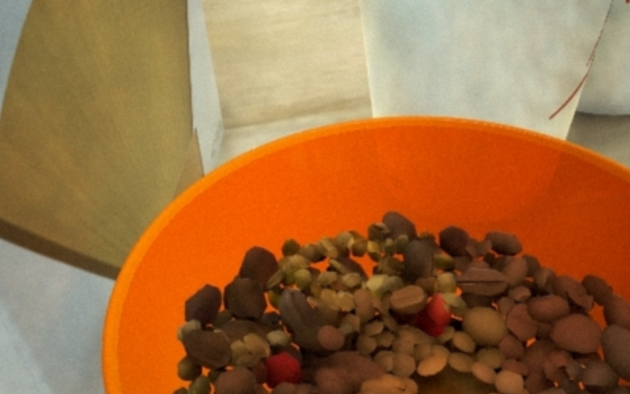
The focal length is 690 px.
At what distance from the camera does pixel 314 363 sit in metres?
0.15

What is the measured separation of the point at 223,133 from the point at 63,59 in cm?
13.5

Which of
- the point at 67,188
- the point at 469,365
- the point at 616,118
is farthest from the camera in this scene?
the point at 616,118

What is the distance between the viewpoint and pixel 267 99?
0.933 feet

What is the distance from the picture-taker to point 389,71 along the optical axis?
0.19 metres

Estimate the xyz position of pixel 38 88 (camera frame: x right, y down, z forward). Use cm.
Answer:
(-4.8, -1.9, 12.0)

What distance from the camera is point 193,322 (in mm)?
146

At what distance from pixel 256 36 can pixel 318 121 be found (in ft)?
0.28

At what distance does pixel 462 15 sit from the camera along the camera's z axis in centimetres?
16.8

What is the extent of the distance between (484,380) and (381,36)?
0.310ft

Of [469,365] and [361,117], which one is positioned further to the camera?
[361,117]

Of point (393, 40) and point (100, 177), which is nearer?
point (100, 177)

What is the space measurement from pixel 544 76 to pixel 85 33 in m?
0.11

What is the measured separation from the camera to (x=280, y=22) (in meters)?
0.34

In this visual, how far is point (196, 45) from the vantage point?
22.6 cm

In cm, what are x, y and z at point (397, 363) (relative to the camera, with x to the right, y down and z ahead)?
(1.8, 3.7, 15.5)

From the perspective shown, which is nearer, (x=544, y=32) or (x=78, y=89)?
(x=78, y=89)

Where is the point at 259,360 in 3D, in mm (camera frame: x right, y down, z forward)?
(-11, 33, 141)

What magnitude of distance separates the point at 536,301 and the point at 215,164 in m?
0.13

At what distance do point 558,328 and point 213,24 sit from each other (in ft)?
0.81

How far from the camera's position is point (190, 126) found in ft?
0.70

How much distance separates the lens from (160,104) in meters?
0.19

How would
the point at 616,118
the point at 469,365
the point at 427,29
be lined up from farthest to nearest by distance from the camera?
the point at 616,118, the point at 427,29, the point at 469,365
